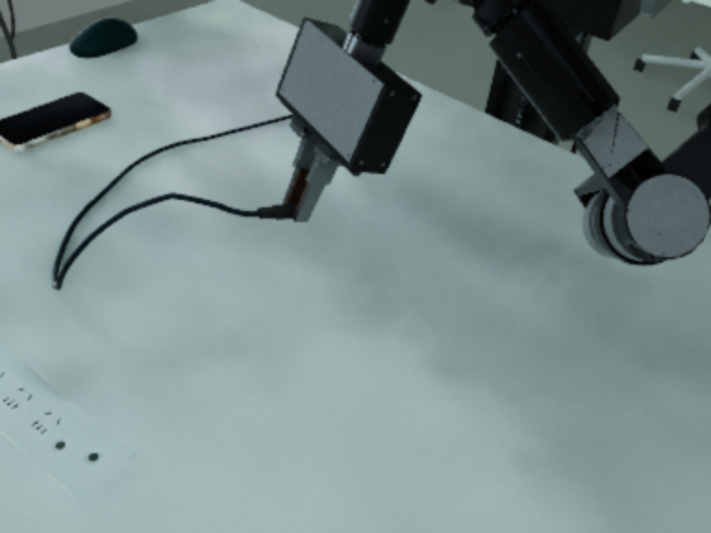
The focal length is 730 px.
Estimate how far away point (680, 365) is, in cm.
83.1
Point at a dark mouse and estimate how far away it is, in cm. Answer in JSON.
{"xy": [87, 45], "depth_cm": 116.9}
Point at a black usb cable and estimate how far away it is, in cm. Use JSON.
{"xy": [162, 198], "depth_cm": 67.6}
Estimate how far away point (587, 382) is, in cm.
79.3
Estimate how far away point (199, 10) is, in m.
1.365
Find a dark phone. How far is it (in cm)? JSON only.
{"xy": [19, 130], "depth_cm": 98.3}
